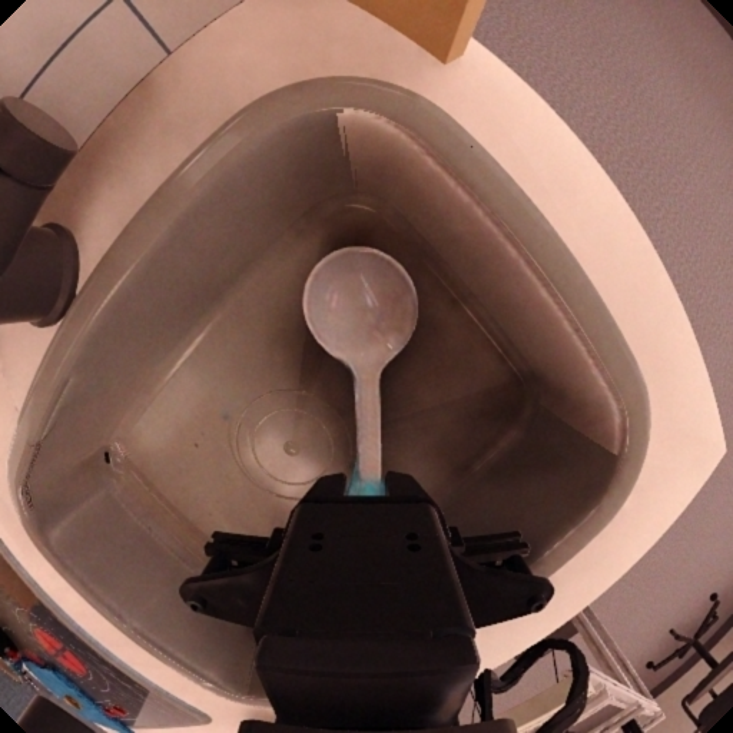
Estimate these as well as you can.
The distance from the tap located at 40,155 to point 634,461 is 7.3in.
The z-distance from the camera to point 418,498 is 2.6in.
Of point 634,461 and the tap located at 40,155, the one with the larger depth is point 634,461.
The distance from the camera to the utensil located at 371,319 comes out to 4.9in.
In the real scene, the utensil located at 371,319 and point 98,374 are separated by 4.2in, point to point.
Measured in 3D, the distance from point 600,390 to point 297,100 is 4.9in.
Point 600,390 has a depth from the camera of 3.6in.
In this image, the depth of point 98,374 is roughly 4.0in.
